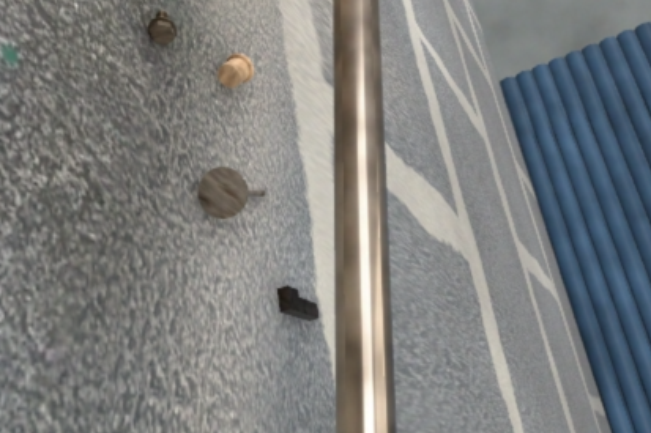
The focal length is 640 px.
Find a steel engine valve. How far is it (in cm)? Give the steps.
Location: (221, 196)
Opposite edges: (212, 215), (242, 174)
Size in the image = √((242 − 212)² + (215 − 174)²) = 51 px
Real size ≈ 3.3 cm
Depth = focal length × real size ÷ size in the image = 640 × 3.3 ÷ 51 = 41.4 cm
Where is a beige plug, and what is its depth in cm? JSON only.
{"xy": [235, 73], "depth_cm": 49.4}
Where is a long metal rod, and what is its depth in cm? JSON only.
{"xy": [368, 276], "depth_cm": 9.6}
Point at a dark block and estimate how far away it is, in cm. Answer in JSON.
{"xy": [286, 306], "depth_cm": 46.6}
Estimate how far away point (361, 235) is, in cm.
9.8
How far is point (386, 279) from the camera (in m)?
0.10
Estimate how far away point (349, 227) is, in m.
0.10
